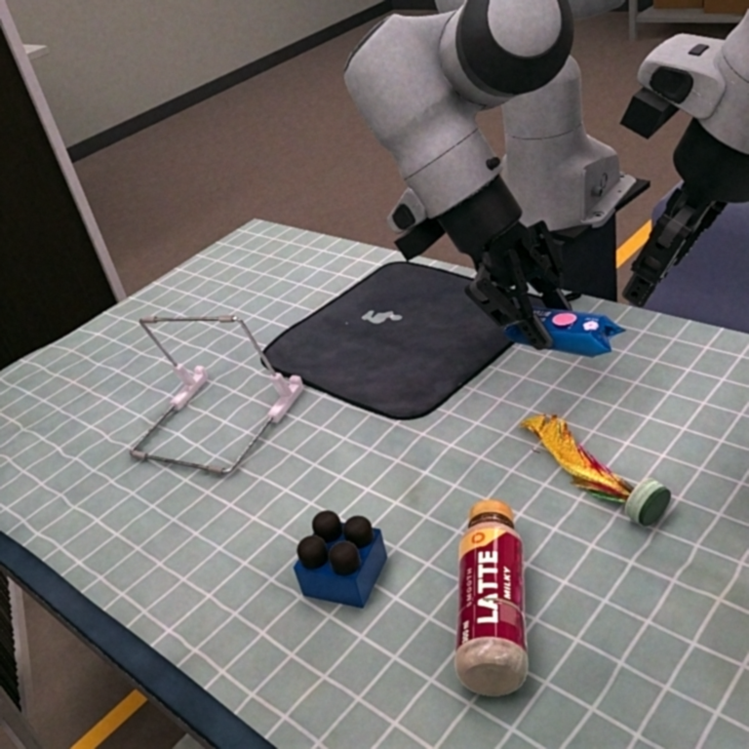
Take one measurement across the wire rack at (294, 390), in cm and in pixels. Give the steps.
Physical size: about 17.4 cm
Edges: (212, 472), (224, 315)
Size in the image = sqrt((224 - 212)^2 + (472 - 315)^2) = 157 px
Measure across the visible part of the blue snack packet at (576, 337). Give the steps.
Physical size: about 4.5 cm
Edges: (574, 354), (580, 312)
Size in the image = sqrt((580 - 574)^2 + (354 - 312)^2) = 42 px
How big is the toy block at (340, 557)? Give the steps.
Physical size: about 7.7 cm
Edges: (331, 601), (349, 517)
Size in the image = sqrt((349 - 331)^2 + (601 - 517)^2) = 86 px
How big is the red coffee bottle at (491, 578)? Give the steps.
Physical size: about 15.7 cm
Edges: (491, 512), (491, 696)
Size in the image = 696 - 512 = 184 px
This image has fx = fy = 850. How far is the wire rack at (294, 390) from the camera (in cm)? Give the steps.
Depth = focal length * physical size / size in the image = 850 * 17.4 / 157 = 94.2 cm
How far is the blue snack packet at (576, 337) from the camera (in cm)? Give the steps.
Depth = focal length * physical size / size in the image = 850 * 4.5 / 42 = 91.1 cm
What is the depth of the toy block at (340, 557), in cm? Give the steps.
Depth = focal length * physical size / size in the image = 850 * 7.7 / 86 = 76.1 cm
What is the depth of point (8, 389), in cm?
116.4
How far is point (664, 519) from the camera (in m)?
0.77
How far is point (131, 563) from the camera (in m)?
0.85
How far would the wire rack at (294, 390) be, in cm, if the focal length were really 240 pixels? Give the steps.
Depth = focal length * physical size / size in the image = 240 * 17.4 / 157 = 26.6 cm
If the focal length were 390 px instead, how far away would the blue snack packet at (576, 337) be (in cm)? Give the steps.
Depth = focal length * physical size / size in the image = 390 * 4.5 / 42 = 41.8 cm
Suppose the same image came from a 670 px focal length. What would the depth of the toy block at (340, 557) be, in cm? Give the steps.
Depth = focal length * physical size / size in the image = 670 * 7.7 / 86 = 60.0 cm
